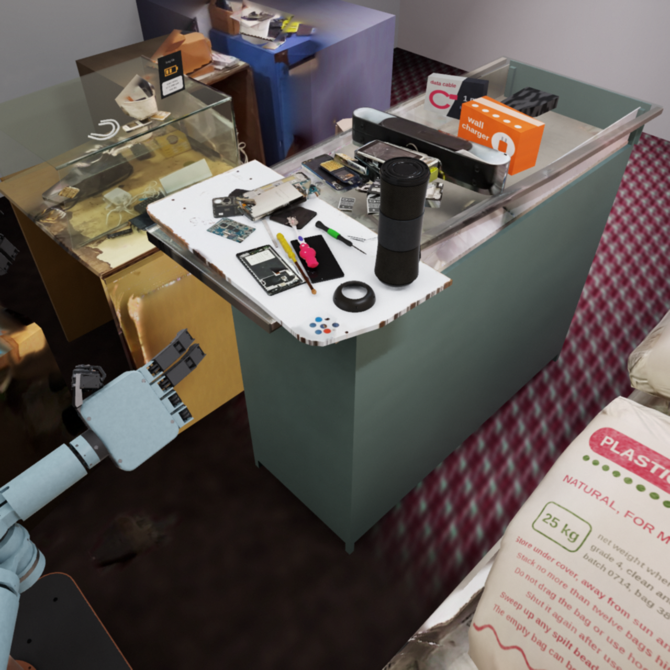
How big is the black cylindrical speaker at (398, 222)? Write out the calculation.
Physical size ≈ 24.6 cm
Endpoints: (391, 287), (407, 156)
Size in the image = √((407 − 391)² + (287 − 156)²) = 132 px
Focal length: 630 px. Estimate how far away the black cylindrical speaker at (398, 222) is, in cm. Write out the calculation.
Distance = focal length × physical size / size in the image = 630 × 24.6 / 132 = 117.4 cm
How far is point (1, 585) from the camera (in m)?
0.715
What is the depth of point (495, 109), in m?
1.578
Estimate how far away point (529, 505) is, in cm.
130.8
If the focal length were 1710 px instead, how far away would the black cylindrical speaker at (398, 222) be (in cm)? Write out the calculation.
Distance = focal length × physical size / size in the image = 1710 × 24.6 / 132 = 318.7 cm
